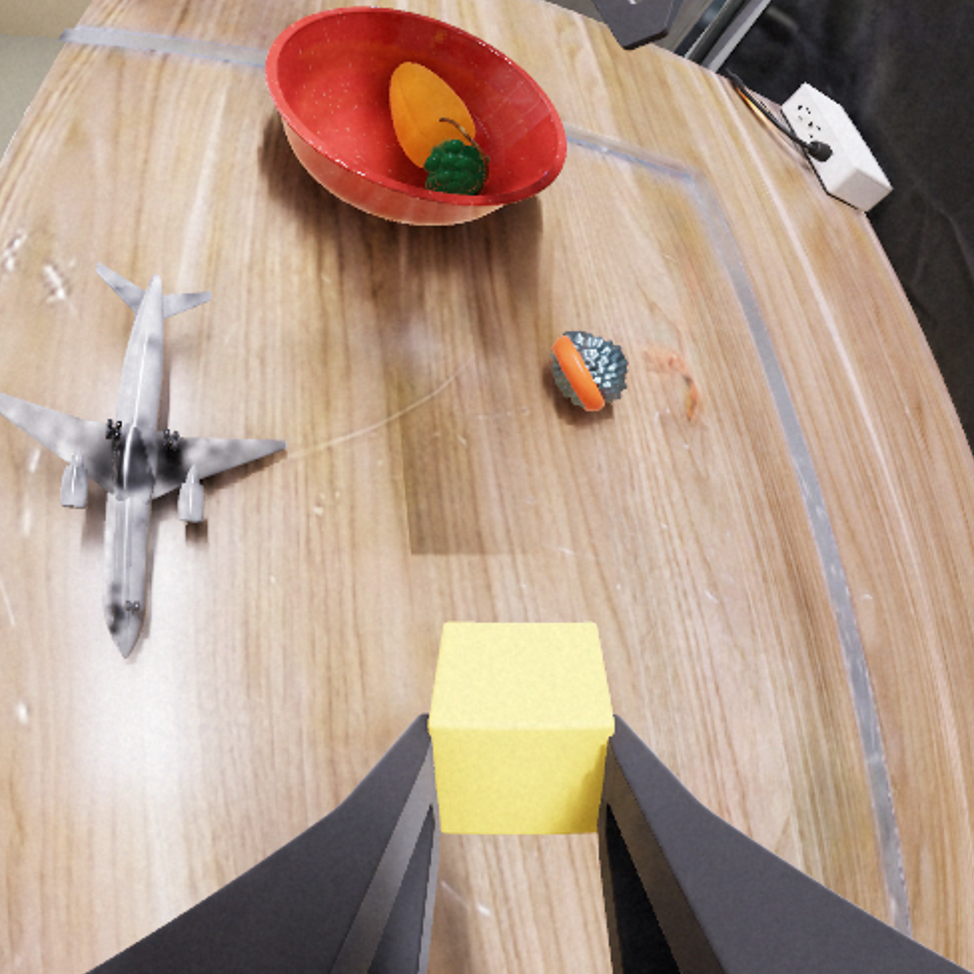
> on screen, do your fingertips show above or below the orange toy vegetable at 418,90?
Below
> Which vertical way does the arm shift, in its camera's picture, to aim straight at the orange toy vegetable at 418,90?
Up
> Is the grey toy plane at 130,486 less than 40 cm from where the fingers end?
Yes
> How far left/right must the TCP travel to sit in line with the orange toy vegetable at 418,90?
Left by 5.2 cm
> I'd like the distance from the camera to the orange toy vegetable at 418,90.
33.3 cm
